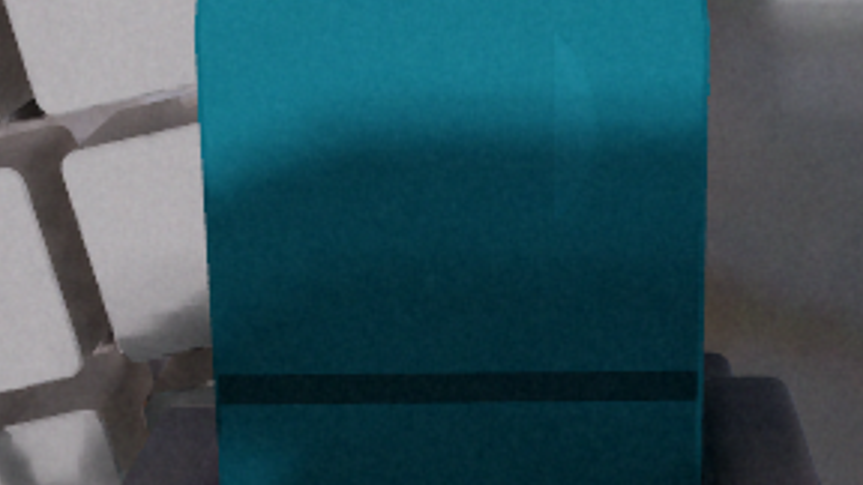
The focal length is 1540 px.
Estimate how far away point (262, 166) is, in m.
0.088
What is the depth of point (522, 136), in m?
0.088
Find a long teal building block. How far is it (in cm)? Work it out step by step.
Pixel: (513, 157)
Edges: (203, 200), (706, 200)
Apparent span = 706 - 203 = 503 px
Actual span ≈ 2.9 cm
Distance from the camera = focal length * actual span / apparent span = 1540 * 2.9 / 503 = 8.9 cm
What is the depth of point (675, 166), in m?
0.089
